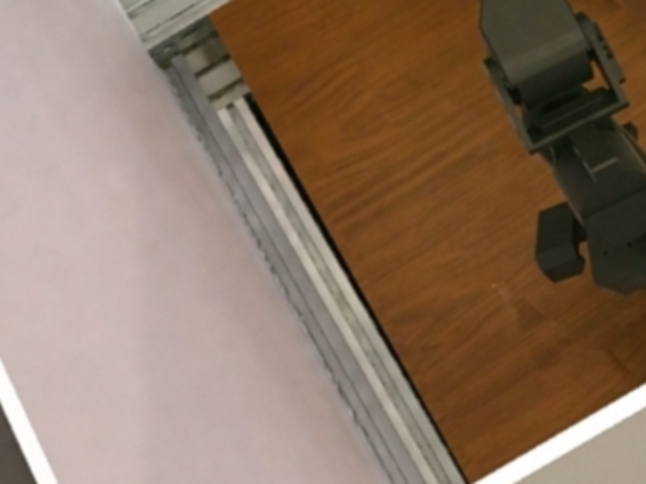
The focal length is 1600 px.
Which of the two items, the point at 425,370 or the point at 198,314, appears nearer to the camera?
the point at 198,314

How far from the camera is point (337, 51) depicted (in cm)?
151.6

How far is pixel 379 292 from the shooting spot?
1.426 m

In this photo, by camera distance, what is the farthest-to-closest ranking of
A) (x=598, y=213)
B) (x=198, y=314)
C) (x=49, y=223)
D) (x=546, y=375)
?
(x=546, y=375), (x=598, y=213), (x=198, y=314), (x=49, y=223)

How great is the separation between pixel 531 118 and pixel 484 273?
30.7cm

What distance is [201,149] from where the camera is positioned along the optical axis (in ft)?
4.989

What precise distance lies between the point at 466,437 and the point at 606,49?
16.45 inches

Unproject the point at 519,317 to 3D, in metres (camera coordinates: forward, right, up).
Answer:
(1.386, 0.171, -0.066)

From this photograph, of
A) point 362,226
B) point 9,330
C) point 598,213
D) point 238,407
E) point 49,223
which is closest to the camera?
point 9,330

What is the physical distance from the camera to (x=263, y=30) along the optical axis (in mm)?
1543

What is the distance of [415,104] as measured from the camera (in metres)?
1.478

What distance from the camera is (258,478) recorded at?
765mm

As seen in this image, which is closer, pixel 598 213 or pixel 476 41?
pixel 598 213

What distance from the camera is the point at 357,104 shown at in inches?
58.77

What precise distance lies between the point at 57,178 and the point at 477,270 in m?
0.744

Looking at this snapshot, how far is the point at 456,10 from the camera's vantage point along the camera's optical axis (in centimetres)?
150.0

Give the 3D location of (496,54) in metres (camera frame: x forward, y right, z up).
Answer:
(1.072, 0.116, 0.126)

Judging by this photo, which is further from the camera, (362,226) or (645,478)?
(362,226)

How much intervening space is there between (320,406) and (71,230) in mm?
576

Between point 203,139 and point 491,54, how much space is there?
539mm

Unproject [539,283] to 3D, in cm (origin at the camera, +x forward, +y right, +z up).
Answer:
(139.2, 19.0, -3.7)

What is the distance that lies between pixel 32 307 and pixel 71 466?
82 mm

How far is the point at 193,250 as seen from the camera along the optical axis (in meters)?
1.025
